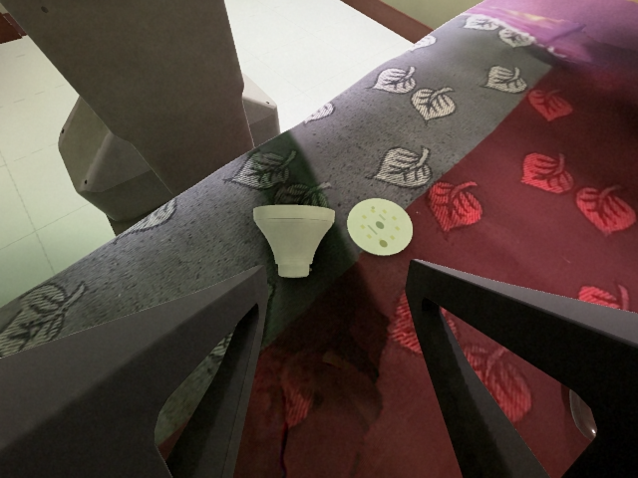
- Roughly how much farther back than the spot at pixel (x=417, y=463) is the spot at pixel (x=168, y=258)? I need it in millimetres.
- The spot at pixel (x=168, y=258) is farther by 55 millimeters.
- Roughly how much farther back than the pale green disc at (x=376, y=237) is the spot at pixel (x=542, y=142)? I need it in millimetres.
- The spot at pixel (x=542, y=142) is farther by 58 millimeters.
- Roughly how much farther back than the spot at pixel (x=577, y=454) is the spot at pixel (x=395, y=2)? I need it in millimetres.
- The spot at pixel (x=395, y=2) is farther by 1293 millimeters.
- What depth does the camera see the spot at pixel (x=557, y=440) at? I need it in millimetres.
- About 152 millimeters.
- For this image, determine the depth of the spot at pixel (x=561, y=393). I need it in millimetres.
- Estimated at 163 millimeters.
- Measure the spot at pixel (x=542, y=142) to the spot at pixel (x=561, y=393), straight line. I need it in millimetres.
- The distance is about 241 millimeters.
